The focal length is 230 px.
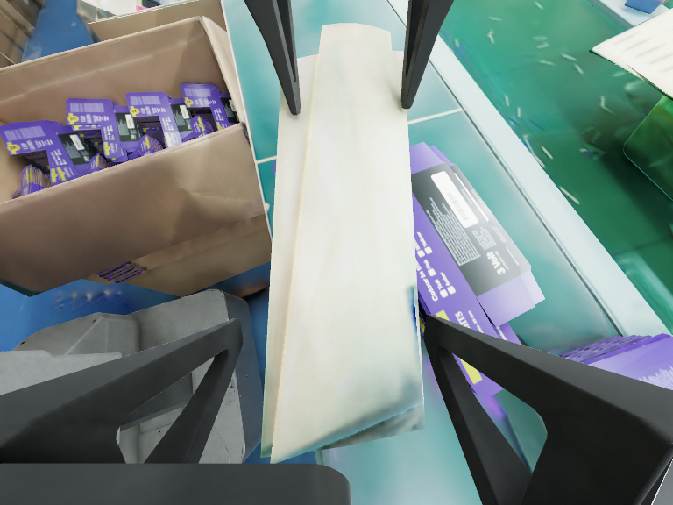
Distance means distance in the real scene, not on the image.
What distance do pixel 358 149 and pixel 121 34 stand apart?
1.54m

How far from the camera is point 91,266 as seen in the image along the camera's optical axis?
1.684 ft

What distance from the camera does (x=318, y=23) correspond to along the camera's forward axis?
1.343 feet

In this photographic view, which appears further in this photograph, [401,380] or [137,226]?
[137,226]

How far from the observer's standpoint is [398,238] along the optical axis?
0.347 feet

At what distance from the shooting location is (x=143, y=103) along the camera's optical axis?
0.62 metres

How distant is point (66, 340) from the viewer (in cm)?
57.5

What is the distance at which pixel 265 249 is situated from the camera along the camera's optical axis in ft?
3.07

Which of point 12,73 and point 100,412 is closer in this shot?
point 100,412

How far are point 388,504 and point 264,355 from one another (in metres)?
0.83

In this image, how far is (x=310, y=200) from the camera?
0.11m

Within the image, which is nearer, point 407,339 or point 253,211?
point 407,339

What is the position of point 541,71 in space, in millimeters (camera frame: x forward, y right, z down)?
(355, 316, -279)

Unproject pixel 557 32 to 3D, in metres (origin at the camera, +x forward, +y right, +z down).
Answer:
(0.386, 0.371, -0.368)

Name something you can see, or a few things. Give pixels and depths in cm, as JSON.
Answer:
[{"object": "folded white strip", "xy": [350, 358], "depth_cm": 8.5}]

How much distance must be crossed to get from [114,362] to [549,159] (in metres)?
0.43

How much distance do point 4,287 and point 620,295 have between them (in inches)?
78.59

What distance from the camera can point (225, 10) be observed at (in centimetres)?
43.8
